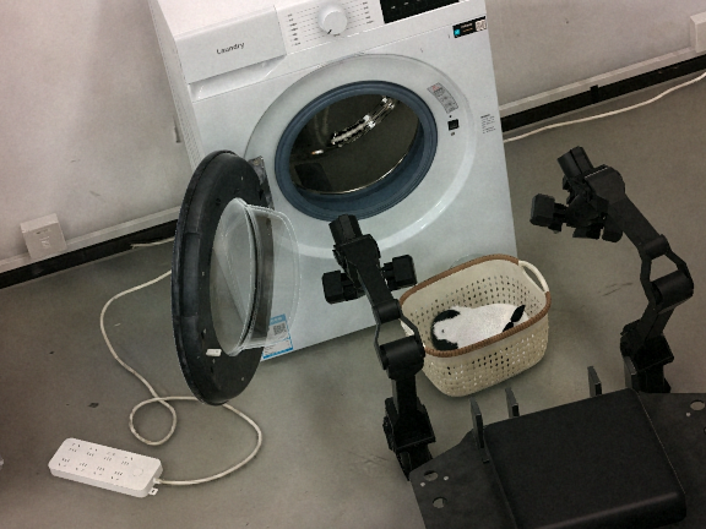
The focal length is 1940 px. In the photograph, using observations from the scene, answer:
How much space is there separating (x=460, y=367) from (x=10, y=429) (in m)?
0.98

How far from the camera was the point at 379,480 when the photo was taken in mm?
3847

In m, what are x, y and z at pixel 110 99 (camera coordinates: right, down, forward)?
(-0.531, -0.362, 4.244)

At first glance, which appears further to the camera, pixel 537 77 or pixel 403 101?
pixel 537 77

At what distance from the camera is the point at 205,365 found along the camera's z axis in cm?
349.4

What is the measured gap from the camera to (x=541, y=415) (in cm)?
359.0

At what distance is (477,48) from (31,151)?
108.7cm

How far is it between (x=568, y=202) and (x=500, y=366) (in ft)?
1.19

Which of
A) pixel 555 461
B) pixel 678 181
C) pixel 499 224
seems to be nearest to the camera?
pixel 555 461

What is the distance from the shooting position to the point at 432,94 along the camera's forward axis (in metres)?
3.83

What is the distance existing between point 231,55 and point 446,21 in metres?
0.42

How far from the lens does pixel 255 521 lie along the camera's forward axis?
3.81m

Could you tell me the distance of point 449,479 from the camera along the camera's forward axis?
11.833ft

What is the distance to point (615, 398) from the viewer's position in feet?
11.79

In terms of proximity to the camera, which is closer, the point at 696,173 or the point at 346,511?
the point at 346,511

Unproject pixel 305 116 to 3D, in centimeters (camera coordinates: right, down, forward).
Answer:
(-9.2, -28.7, 376.8)

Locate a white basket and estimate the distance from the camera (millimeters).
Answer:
[434, 359], 3899 millimeters

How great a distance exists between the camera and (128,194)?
173.76 inches
